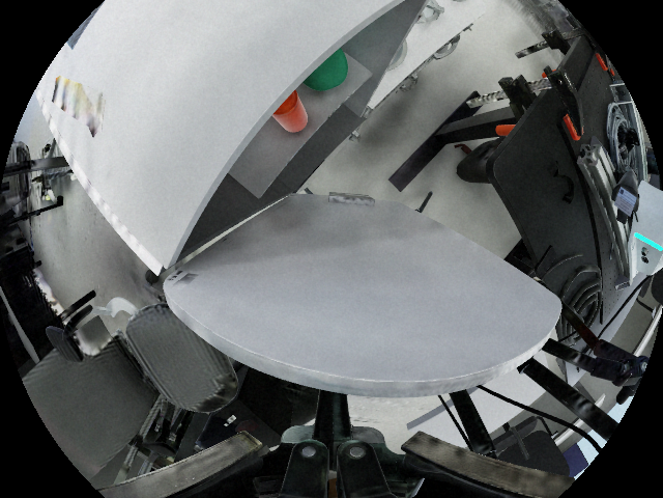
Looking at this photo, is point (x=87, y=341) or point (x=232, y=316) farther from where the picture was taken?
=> point (x=87, y=341)
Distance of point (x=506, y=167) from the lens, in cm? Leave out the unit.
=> 20.1
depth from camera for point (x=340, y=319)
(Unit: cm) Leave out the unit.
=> 8.9
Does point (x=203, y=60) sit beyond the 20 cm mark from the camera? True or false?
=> False
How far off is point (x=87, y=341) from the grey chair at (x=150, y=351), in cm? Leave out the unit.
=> 28.0
